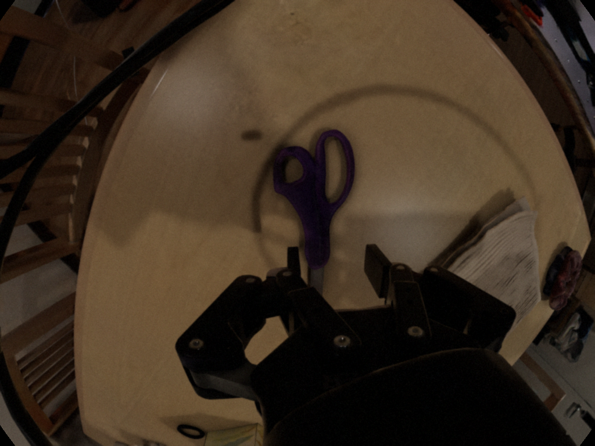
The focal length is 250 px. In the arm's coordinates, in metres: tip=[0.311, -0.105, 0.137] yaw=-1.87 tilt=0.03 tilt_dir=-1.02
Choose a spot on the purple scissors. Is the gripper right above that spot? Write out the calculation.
Purple scissors: at (314, 173)
Going straight down, the gripper lands at: (323, 240)
Gap right in the picture ≈ -0.007 m
Gap up in the picture ≈ 0.056 m
Picture right, in the arm's axes = (cos(yaw), sin(yaw)) = (cos(-1.87), sin(-1.87)) = (-0.295, -0.956)
Picture up, in the arm's axes = (-sin(yaw), cos(yaw)) = (0.956, -0.295)
Move = gap right × picture right + gap up × picture up = -0.007 × (-0.295, -0.956) + 0.056 × (0.956, -0.295) = (0.056, -0.010) m
New position = tip + move = (0.311, -0.105) + (0.056, -0.010) = (0.367, -0.115) m
Length of the move = √(0.056² + (-0.010)²) = 0.057 m
Lined up (within 0.02 m)? 0.057 ≥ 0.02, so no
